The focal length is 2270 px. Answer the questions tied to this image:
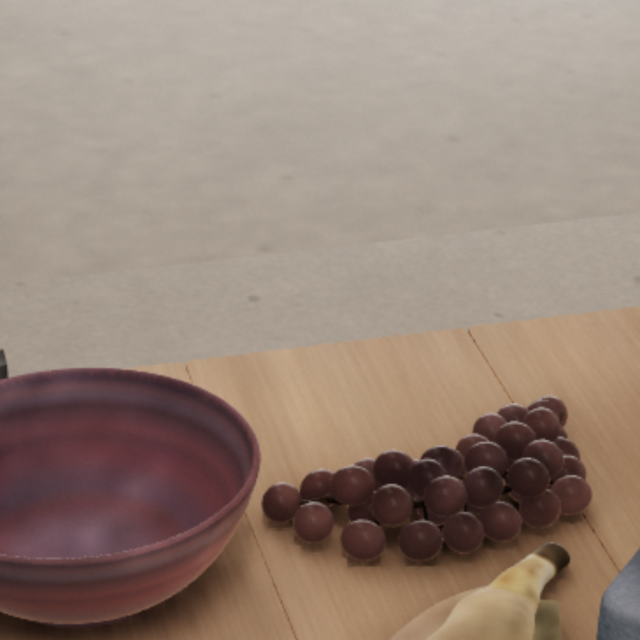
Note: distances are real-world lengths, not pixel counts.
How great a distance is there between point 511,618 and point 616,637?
9.95 inches

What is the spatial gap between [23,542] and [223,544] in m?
0.107

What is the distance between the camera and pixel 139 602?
35.81 inches

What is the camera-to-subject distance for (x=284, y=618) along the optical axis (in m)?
0.949

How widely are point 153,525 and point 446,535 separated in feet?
0.420

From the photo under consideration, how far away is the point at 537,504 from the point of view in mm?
998

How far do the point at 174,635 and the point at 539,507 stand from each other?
0.174 metres

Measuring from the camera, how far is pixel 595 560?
0.986m

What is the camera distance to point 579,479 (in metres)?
1.012

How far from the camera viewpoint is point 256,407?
3.621ft

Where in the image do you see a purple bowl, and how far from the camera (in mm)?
(4, 479), 1001 mm

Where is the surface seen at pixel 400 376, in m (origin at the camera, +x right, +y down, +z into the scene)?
(0.040, 0.028, 1.130)

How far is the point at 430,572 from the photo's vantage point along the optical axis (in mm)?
978

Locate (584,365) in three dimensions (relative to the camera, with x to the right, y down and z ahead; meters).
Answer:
(0.133, 0.023, 1.139)

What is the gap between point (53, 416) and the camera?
101.2 centimetres
